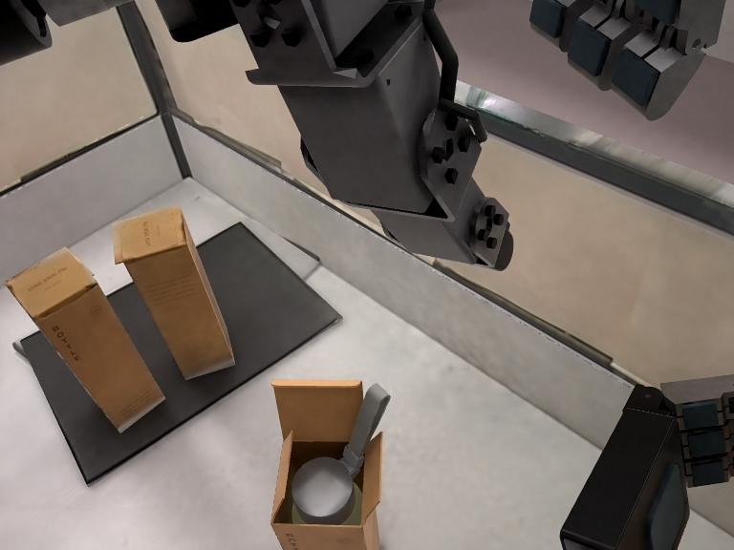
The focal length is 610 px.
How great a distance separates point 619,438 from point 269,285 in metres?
0.53

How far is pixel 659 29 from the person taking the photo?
0.821ft

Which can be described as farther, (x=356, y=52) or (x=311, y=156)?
(x=311, y=156)

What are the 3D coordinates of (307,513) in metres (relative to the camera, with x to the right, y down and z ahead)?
(-0.042, 0.168, 0.426)

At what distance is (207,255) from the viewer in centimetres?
88.7

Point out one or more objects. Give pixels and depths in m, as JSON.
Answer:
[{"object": "brown box", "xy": [59, 297], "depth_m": 0.556}]

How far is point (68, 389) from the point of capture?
0.74 metres

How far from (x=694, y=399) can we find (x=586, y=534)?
0.14 meters

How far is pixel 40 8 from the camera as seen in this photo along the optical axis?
0.18m

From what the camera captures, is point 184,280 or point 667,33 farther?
point 184,280

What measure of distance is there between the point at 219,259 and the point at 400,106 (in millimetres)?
771

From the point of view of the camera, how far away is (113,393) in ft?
2.16

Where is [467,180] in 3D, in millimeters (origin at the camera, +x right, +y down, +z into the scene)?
(28, -26, 169)

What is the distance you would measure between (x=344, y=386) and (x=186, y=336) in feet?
1.13

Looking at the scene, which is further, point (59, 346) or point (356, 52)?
point (59, 346)

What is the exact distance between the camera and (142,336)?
792mm

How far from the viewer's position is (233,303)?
821 millimetres

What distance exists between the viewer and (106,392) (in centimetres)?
65.0
